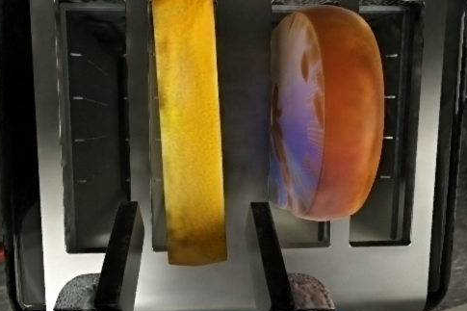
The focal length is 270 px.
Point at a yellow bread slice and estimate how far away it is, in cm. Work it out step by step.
Position in the image: (190, 240)
Endpoints: (159, 122), (219, 118)
Size in the image = √((219 − 159)² + (122 − 118)²) = 60 px
Physical size ≈ 2.2 cm
Distance = focal length × physical size ÷ size in the image = 270 × 2.2 ÷ 60 = 9.9 cm
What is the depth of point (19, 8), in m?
0.138
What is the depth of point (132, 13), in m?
0.139
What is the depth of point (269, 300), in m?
0.077
